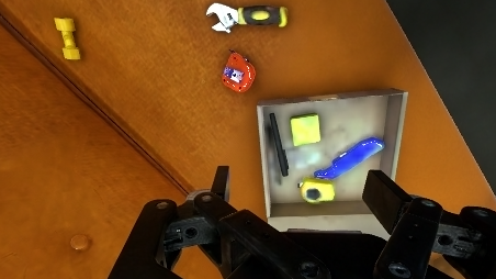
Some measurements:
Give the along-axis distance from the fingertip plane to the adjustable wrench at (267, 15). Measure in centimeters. approx. 32.0 cm
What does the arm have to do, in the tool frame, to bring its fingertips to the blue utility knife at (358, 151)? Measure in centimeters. right: 18.2 cm, down: 9.5 cm, forward: 30.2 cm
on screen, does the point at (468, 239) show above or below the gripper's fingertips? below
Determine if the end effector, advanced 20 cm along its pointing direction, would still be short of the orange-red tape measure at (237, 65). yes
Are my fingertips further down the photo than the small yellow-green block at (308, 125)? yes
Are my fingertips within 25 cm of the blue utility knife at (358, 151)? no
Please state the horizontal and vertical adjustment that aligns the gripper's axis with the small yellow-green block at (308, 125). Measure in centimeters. right: 8.2 cm, down: 4.7 cm
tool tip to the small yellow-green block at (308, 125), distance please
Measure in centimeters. approx. 32.3 cm
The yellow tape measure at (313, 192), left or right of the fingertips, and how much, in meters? right: 0.106 m
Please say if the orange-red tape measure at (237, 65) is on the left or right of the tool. left
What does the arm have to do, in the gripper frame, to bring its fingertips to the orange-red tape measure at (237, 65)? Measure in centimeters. left: 5.0 cm, up: 5.7 cm, forward: 31.1 cm
